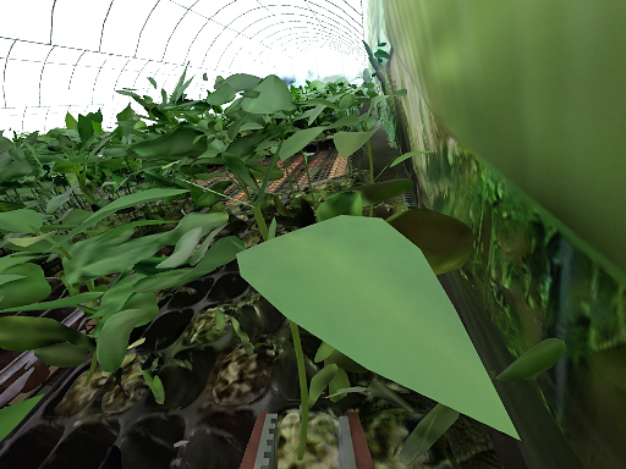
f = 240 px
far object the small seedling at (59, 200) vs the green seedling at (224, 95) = The green seedling.
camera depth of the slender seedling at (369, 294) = 1.0 inches.
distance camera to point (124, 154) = 12.7 inches.
